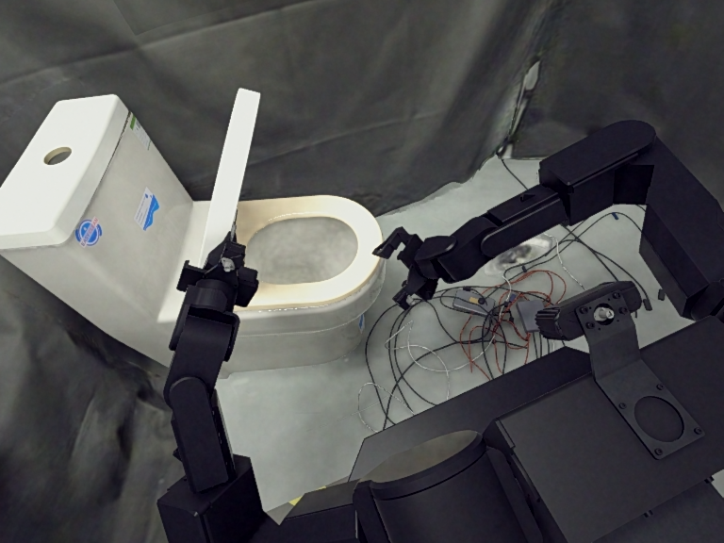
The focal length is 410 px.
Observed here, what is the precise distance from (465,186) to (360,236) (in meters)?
0.750

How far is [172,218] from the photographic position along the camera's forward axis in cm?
92.9

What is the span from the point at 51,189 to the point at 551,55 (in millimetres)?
1481

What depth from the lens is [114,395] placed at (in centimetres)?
100.2

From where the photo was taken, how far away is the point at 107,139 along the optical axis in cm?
74.1

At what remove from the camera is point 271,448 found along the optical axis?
1.078 m

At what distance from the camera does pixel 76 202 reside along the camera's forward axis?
2.159 feet

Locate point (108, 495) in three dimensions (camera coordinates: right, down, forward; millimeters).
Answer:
(-600, 531, 980)

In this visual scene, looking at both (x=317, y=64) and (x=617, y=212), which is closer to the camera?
(x=317, y=64)

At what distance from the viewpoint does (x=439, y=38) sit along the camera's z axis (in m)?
1.109

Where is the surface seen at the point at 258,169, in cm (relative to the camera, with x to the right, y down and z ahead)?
(-30.2, -29.9, 121.0)

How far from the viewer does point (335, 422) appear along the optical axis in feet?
3.611

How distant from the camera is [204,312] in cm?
53.9

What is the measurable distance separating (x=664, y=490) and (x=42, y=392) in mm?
1031

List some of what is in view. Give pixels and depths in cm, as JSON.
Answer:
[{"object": "toilet tank cover", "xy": [41, 191], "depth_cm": 64.8}, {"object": "cream toilet seat", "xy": [343, 287], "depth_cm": 85.7}, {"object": "white toilet lid", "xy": [223, 185], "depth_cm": 61.8}]

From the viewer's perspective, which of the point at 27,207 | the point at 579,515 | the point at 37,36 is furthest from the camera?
the point at 37,36

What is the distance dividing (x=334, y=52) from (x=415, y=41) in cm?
22.2

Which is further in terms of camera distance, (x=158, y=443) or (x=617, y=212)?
(x=617, y=212)
